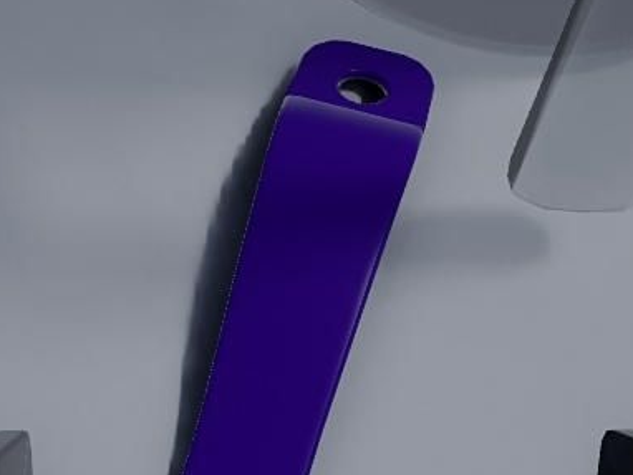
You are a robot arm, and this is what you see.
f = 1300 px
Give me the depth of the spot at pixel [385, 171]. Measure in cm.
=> 16 centimetres.
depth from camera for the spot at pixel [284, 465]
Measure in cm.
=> 15 centimetres.
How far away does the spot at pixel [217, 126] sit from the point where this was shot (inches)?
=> 7 inches.
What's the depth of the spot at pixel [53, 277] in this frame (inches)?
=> 6 inches.
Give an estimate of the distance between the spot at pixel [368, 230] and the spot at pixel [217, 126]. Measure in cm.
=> 3 centimetres.
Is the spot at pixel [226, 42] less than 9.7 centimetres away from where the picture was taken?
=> Nope.
